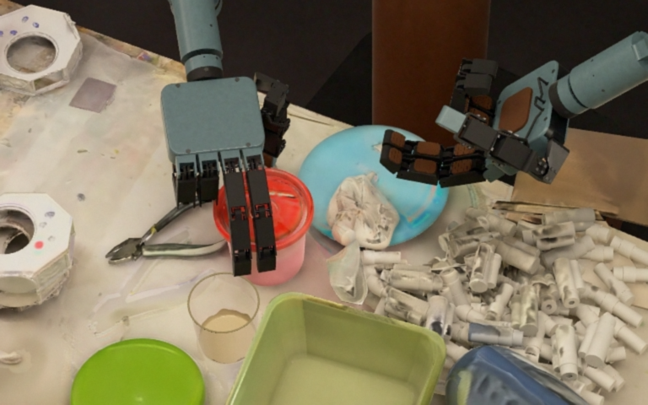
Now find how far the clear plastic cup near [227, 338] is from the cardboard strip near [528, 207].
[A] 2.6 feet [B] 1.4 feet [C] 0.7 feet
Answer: [B] 1.4 feet
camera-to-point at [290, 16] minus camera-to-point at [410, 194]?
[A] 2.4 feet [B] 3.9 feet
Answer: [B] 3.9 feet
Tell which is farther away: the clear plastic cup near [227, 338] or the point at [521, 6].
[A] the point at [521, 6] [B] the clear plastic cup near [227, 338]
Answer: [A] the point at [521, 6]
